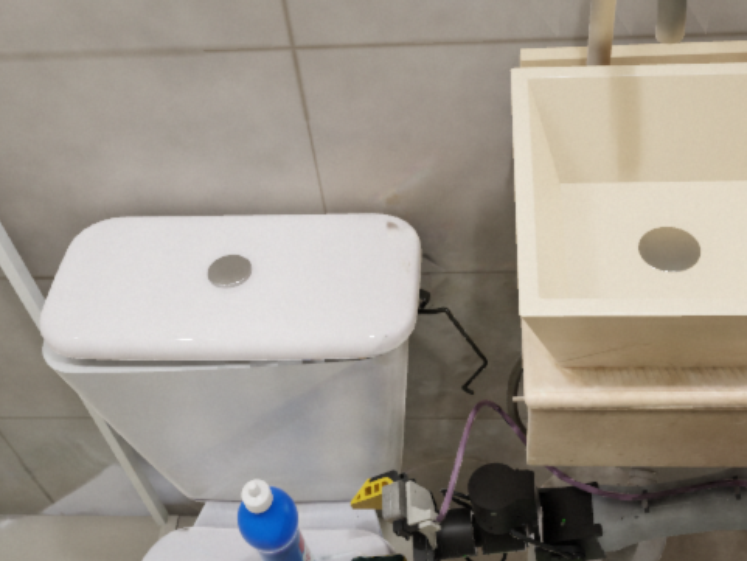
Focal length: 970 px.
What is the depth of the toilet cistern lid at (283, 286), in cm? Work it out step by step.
True size: about 40.2 cm
Edges: (50, 290), (419, 285)
Apparent size = sqrt((419 - 50)^2 + (290 - 285)^2) = 369 px
Distance from the camera = focal length * true size / apparent size = 970 * 40.2 / 369 = 105.7 cm
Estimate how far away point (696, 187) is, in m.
0.918
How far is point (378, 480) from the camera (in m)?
1.149
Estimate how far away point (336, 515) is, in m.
1.300
